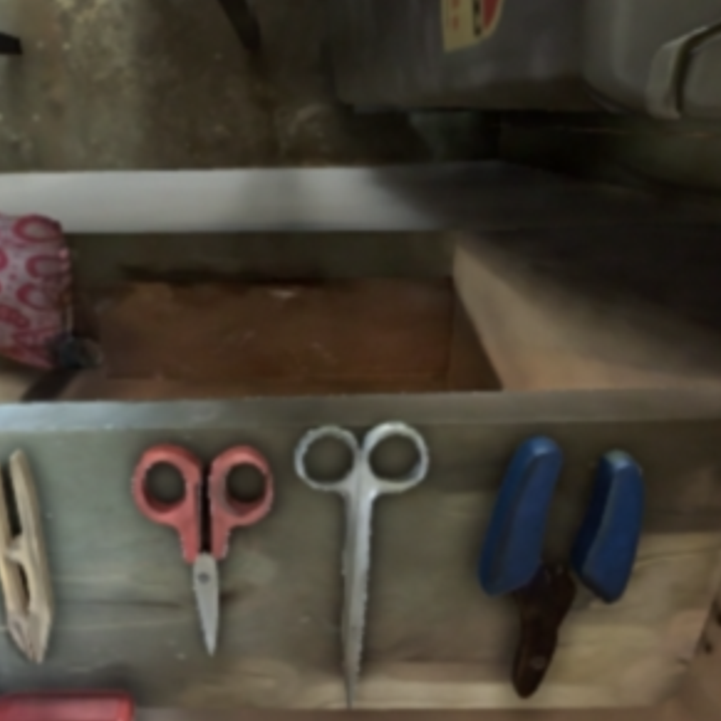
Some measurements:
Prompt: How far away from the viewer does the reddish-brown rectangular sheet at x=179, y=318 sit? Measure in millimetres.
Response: approximately 663 mm

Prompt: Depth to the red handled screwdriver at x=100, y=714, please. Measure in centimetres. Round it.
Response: approximately 29 cm

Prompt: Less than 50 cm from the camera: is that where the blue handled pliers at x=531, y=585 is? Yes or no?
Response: yes

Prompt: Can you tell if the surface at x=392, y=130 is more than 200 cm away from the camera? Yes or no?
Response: no

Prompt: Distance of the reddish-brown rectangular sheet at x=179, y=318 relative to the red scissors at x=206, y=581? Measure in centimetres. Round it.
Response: approximately 44 cm

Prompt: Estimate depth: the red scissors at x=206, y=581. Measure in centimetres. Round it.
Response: approximately 28 cm

